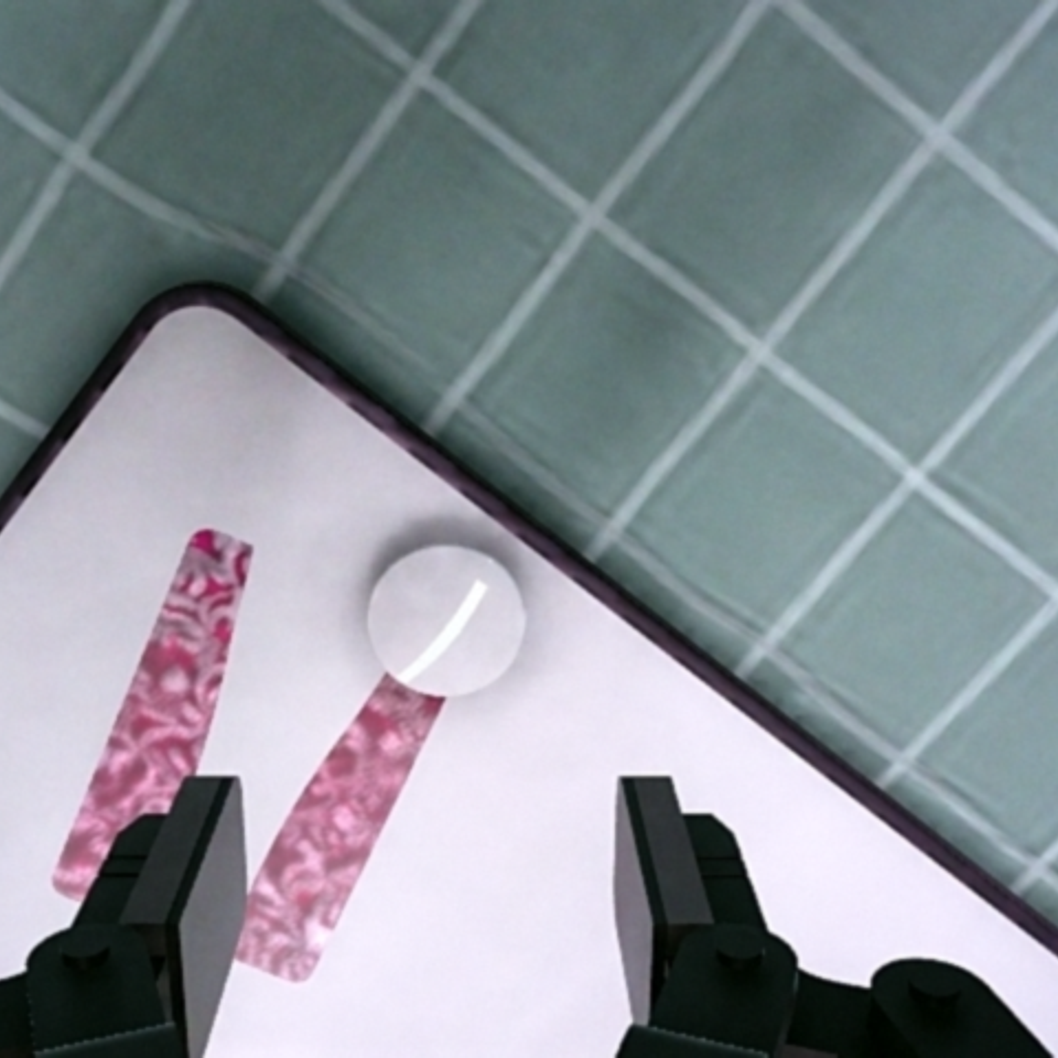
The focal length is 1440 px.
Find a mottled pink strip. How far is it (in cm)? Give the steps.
Location: (170, 719)
Endpoints: (121, 705), (206, 740)
Size in pixels = sqrt((206 - 121)^2 + (740 - 705)^2) = 92 px
True size ≈ 1.8 cm
Depth = focal length * true size / size in pixels = 1440 * 1.8 / 92 = 28.2 cm
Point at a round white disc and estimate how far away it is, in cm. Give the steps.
Location: (437, 616)
Endpoints: (365, 619), (526, 619)
Size in pixels = 526 - 365 = 161 px
True size ≈ 2.9 cm
Depth = focal length * true size / size in pixels = 1440 * 2.9 / 161 = 25.9 cm
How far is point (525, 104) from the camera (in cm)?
25.0
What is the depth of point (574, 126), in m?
0.25
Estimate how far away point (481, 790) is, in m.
0.28
